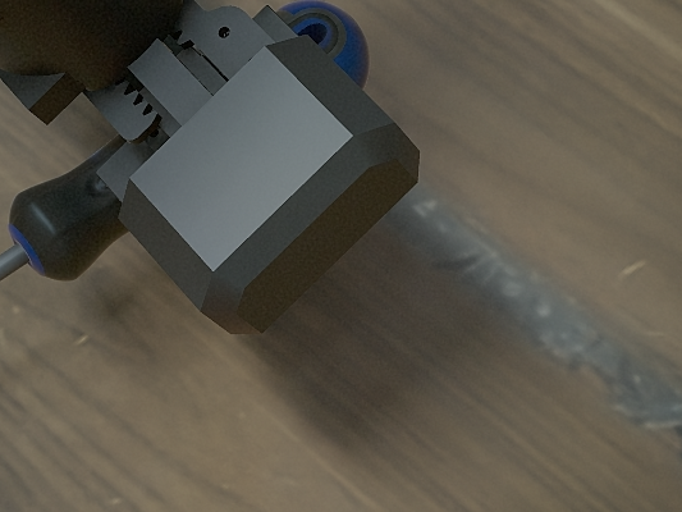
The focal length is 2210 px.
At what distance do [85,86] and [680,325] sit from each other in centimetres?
19.3

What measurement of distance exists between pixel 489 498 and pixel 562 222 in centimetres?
9.3

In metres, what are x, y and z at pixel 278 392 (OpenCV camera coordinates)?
(-0.017, 0.038, 0.617)

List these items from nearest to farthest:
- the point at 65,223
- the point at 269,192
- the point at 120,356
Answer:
the point at 269,192 < the point at 65,223 < the point at 120,356

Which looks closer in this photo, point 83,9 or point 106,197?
point 83,9

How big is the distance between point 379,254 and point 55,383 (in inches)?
3.94

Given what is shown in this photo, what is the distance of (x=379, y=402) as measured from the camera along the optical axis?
614 mm

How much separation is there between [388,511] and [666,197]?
0.130 meters

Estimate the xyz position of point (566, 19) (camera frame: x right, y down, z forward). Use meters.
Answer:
(0.070, -0.073, 0.687)

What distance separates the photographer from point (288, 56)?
50.8 cm

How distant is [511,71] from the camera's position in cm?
67.7

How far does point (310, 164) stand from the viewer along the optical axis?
1.622 feet

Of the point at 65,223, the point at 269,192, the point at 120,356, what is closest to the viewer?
the point at 269,192

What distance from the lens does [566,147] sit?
66.0 cm

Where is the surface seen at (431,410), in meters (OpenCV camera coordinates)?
(0.025, 0.043, 0.612)

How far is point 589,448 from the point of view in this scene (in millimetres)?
604

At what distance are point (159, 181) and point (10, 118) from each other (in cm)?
17.9

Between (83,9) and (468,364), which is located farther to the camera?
(468,364)

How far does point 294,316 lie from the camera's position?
631 millimetres

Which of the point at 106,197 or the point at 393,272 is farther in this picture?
the point at 393,272

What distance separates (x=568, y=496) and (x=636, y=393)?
0.123ft

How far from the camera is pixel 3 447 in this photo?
2.004 feet

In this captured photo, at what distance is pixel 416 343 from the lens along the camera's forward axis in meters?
0.624
